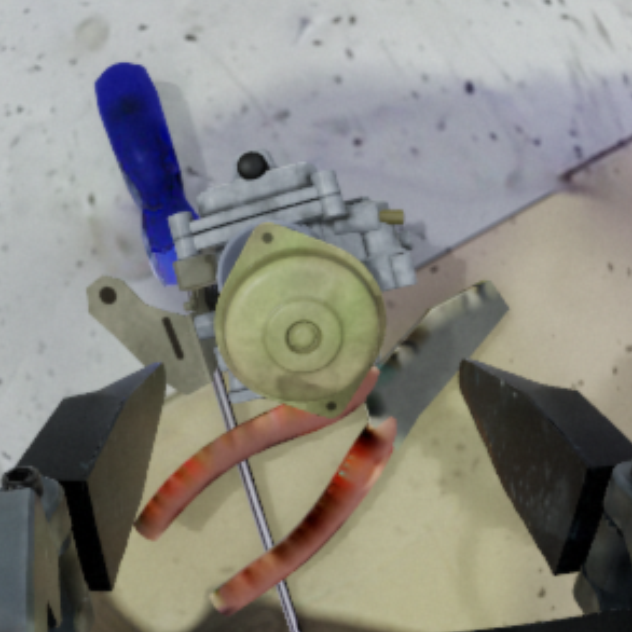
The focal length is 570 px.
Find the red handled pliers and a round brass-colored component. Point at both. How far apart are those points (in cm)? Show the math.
Red handled pliers: at (419, 348), depth ~ 22.9 cm
Round brass-colored component: at (324, 318), depth ~ 16.0 cm
Gap in the image plane ~ 4.5 cm
Depth gap = 22.9 - 16.0 = 6.9 cm
Distance = sqrt(gap in the image plane**2 + depth gap**2) = sqrt(4.5**2 + 6.9**2) = 8.2 cm
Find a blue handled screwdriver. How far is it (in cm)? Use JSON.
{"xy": [136, 126], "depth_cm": 21.2}
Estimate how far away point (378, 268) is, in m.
0.174
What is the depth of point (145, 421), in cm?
10.9
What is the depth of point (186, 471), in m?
0.236
